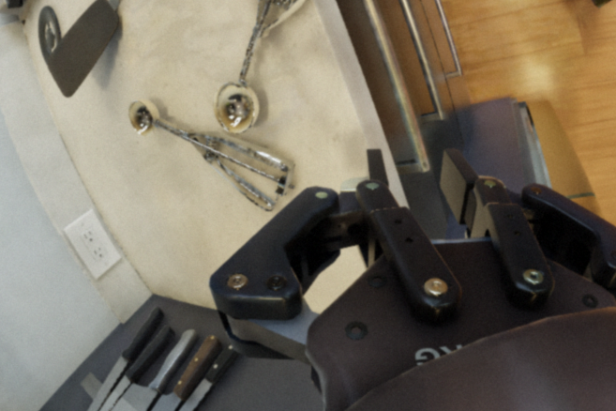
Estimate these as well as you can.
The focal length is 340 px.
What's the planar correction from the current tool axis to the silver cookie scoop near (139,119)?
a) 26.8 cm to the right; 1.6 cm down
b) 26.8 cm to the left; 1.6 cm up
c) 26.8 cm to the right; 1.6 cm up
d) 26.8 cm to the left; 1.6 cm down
d

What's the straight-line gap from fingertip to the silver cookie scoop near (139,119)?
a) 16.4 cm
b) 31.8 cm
b

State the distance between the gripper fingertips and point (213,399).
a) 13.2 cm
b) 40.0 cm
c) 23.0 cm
b

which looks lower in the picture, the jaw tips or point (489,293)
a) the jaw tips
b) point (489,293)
b

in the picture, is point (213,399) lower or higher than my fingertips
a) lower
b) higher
a

